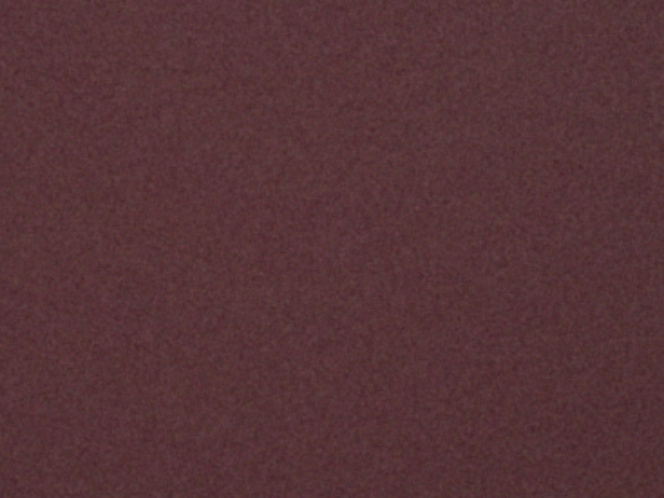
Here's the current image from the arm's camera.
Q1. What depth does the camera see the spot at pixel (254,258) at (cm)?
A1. About 2.1 centimetres

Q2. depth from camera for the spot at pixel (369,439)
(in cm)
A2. About 2.2 centimetres

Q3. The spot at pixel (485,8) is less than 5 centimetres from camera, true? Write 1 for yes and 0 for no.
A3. 1

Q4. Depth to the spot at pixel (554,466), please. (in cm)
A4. About 2.4 centimetres

